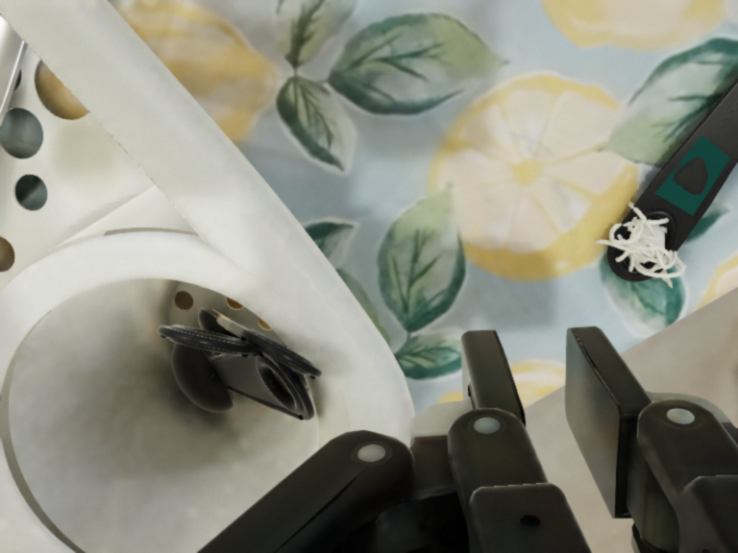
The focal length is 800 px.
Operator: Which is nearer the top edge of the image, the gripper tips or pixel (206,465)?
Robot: the gripper tips
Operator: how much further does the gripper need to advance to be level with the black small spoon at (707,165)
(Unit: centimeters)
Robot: 12.7 centimeters
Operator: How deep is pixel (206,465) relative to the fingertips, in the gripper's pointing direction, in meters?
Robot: 0.094 meters
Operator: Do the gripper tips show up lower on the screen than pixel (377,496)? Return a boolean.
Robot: false
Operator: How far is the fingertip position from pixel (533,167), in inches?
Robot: 5.7 inches
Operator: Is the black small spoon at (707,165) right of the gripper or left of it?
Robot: right
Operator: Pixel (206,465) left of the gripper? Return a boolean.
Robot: true
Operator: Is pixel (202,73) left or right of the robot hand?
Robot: left
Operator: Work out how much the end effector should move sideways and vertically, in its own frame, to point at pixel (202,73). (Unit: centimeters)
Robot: left: 9.6 centimeters, up: 4.7 centimeters
